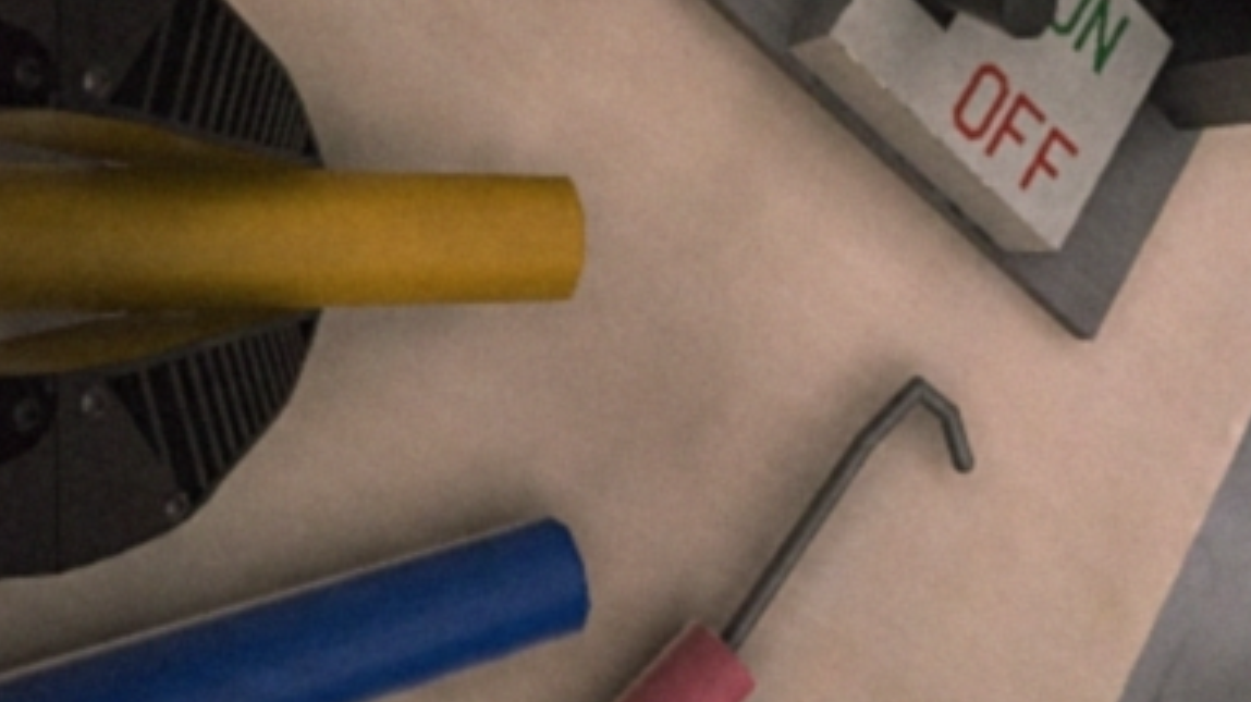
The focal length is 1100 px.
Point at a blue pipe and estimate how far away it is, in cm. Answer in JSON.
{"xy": [426, 599], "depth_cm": 19.7}
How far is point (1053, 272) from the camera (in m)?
0.279
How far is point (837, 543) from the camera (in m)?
0.259
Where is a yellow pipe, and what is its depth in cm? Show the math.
Pixel: (367, 243)
Edges: (223, 166), (223, 309)
Apparent size = 309 - 166 = 143 px
True size ≈ 2.2 cm
Depth = focal length * true size / apparent size = 1100 * 2.2 / 143 = 16.9 cm
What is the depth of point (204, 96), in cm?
14.5
